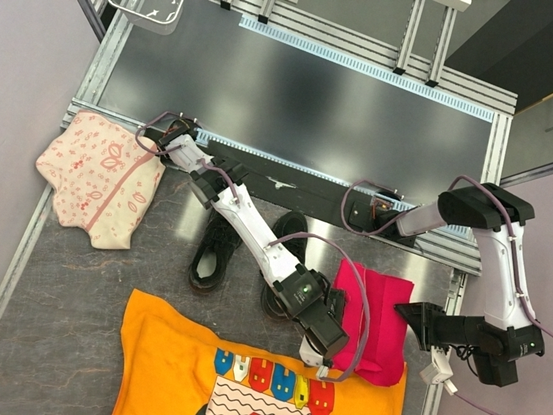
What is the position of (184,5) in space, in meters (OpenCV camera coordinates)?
(-0.271, -0.595, 1.091)

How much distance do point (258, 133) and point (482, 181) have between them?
69.1cm

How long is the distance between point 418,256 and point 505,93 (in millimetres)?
611

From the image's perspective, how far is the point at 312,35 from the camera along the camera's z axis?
113.8 centimetres

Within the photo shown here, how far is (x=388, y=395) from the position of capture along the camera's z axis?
93.5 cm

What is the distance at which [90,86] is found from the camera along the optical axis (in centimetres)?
101.1

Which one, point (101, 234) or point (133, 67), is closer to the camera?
point (101, 234)

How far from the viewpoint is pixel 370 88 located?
113.7 centimetres

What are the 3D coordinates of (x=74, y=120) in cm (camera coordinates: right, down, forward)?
(-53.7, -23.1, 97.6)

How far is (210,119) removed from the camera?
104.7cm

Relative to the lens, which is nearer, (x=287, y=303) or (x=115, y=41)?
(x=287, y=303)

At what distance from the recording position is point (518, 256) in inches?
24.74

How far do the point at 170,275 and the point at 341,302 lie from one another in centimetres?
45.9

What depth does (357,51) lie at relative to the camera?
1.152 m

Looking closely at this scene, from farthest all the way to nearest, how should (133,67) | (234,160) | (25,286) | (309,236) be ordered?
1. (133,67)
2. (25,286)
3. (234,160)
4. (309,236)

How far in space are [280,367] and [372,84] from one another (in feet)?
2.761

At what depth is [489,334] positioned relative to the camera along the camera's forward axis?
667 mm

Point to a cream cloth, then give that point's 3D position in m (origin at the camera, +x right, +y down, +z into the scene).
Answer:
(110, 190), at (-0.431, -0.045, 0.954)
